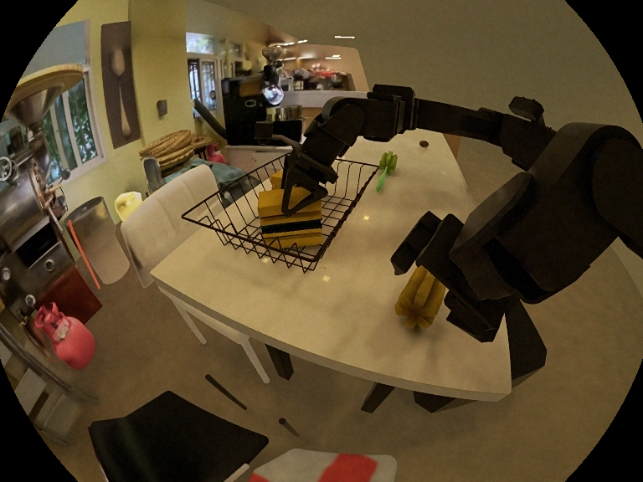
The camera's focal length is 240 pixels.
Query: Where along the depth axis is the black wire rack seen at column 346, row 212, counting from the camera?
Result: Depth: 0.355 meters.
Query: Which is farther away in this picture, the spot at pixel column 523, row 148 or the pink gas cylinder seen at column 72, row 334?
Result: The pink gas cylinder seen at column 72, row 334 is the more distant one.
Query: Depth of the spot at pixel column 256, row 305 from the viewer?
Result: Depth: 0.314 meters.
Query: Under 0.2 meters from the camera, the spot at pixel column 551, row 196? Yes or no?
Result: Yes.
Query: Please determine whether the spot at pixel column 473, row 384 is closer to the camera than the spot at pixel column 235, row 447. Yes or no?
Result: Yes.
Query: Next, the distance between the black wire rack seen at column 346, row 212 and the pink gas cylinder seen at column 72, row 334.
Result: About 1.501 meters, straight-line.
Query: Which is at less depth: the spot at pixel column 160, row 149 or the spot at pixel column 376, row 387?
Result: The spot at pixel column 376, row 387, I think.
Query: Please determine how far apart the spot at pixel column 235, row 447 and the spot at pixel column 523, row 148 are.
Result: Around 0.988 meters.
